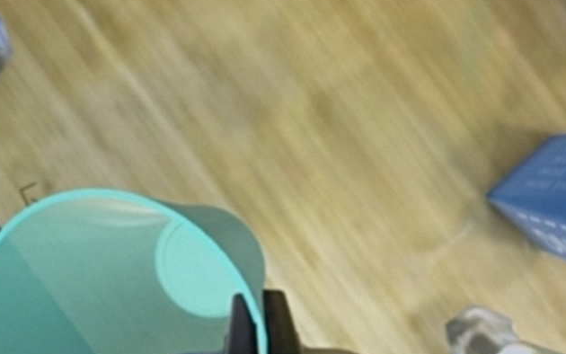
How far into the scene is the spot at pixel (367, 344), counting from the camera? Report lengths in centimeters. -> around 24.3 cm
Can you measure the spot at pixel (66, 120) to the spot at pixel (356, 273)? Report lengths in centimeters. -> around 22.8 cm
For this image, determine the depth of the spot at pixel (66, 120). Report lengths in centimeters. -> around 24.8 cm
The spot at pixel (416, 296) is how far from the camera? Report lengths in centimeters. -> around 24.0 cm
Looking at this photo, what's the depth of the spot at pixel (503, 10)? Report lengths in centimeters. -> around 23.1 cm
What's the as-the-crow-flies distance from the spot at pixel (416, 296) to the spot at pixel (490, 22)? Report lengths in centimeters. -> around 17.0 cm
Checking: how far is the spot at pixel (367, 344) from the spot at pixel (503, 10)? Report lengths in centimeters. -> around 21.8 cm
